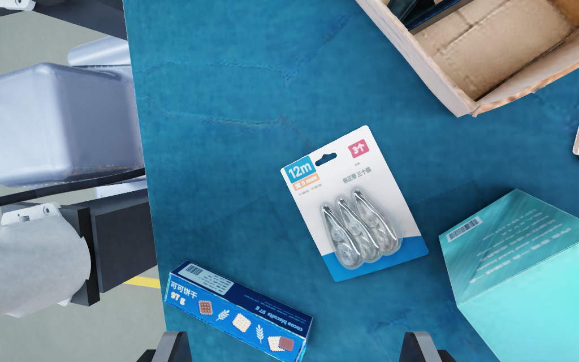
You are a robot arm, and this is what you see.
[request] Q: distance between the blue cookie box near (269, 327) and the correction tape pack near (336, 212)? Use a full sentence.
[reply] A string stretched from the blue cookie box near (269, 327) to the correction tape pack near (336, 212) would measure 168 mm.
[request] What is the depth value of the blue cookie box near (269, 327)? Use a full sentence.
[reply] Along the camera's viewing axis, the blue cookie box near (269, 327) is 411 mm out.
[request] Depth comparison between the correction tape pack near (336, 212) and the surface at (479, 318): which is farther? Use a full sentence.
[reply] Out of the correction tape pack near (336, 212) and the surface at (479, 318), the one further from the camera is the correction tape pack near (336, 212).
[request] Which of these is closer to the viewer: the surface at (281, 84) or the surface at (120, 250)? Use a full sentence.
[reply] Looking at the surface at (281, 84) and the surface at (120, 250), what sits nearer the lens is the surface at (281, 84).
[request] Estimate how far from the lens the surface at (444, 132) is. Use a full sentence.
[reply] The surface at (444, 132) appears at a camera distance of 351 mm.
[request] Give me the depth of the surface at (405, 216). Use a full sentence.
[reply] The surface at (405, 216) is at a depth of 376 mm.
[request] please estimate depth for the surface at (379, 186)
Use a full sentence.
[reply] Seen from the camera, the surface at (379, 186) lies at a depth of 380 mm.
